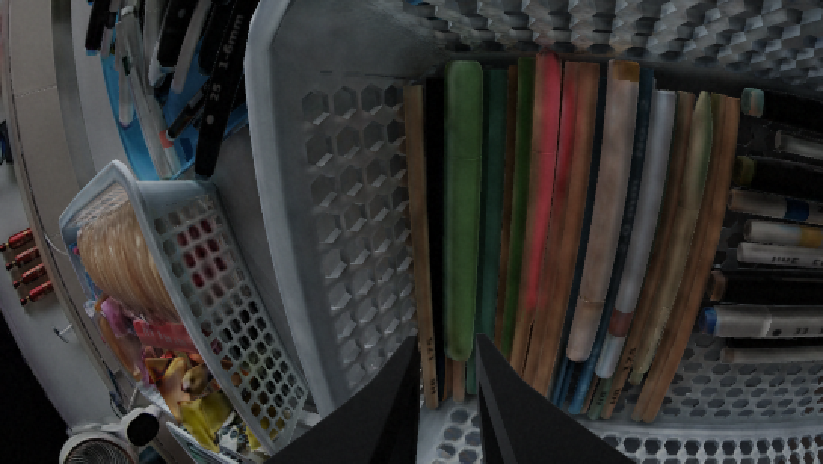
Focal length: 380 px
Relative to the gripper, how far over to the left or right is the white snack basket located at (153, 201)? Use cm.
Left 17.0 centimeters
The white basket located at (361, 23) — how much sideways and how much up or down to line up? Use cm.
Left 2.7 centimeters; up 9.6 centimeters
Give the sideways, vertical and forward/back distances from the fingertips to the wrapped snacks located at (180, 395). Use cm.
Left 17.9 centimeters; down 10.3 centimeters; forward 3.8 centimeters
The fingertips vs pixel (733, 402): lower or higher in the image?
Higher
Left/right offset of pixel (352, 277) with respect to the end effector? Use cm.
Left 3.6 centimeters
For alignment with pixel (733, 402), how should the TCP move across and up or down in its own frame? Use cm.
Right 16.7 centimeters; down 8.1 centimeters
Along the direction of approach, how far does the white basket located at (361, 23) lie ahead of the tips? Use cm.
3.5 centimeters
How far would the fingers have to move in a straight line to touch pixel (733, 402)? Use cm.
18.6 centimeters
